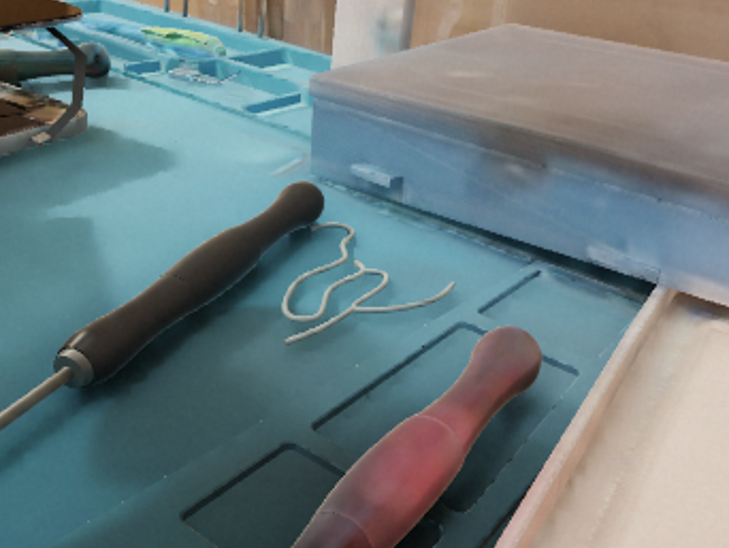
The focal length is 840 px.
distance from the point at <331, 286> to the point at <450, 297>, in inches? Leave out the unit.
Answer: 1.3
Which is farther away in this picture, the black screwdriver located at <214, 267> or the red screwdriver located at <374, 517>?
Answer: black screwdriver
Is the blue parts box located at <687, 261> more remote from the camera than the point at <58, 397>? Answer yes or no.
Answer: Yes.
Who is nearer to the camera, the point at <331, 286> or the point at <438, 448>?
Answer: point at <438, 448>
